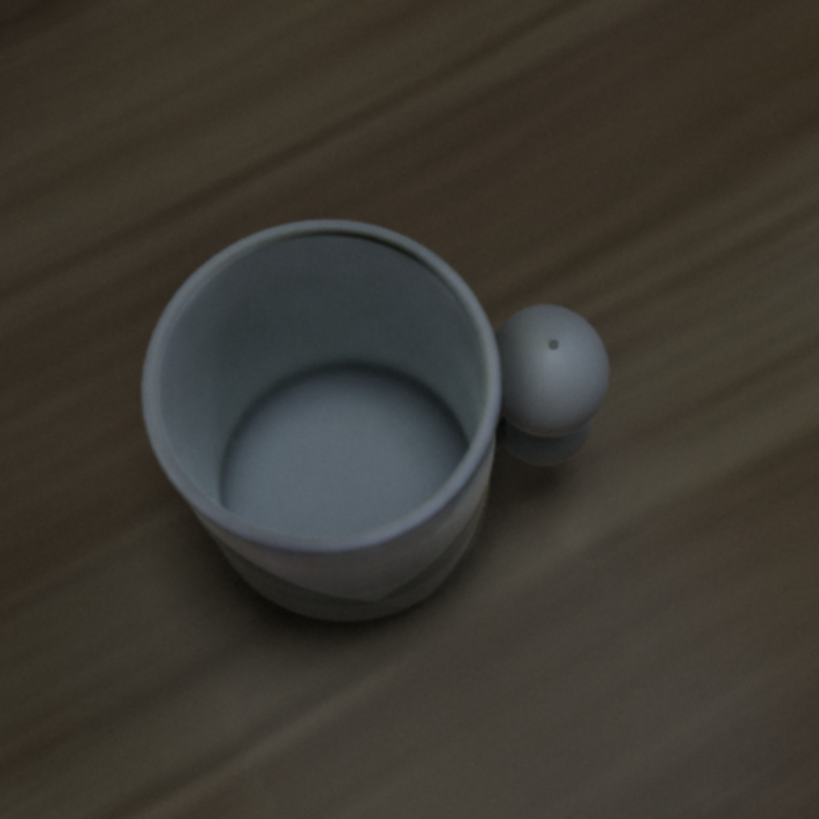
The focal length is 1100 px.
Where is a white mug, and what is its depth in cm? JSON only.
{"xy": [308, 374], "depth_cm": 36.6}
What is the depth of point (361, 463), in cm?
36.0
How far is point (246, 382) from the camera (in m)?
0.342
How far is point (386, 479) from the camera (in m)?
0.359
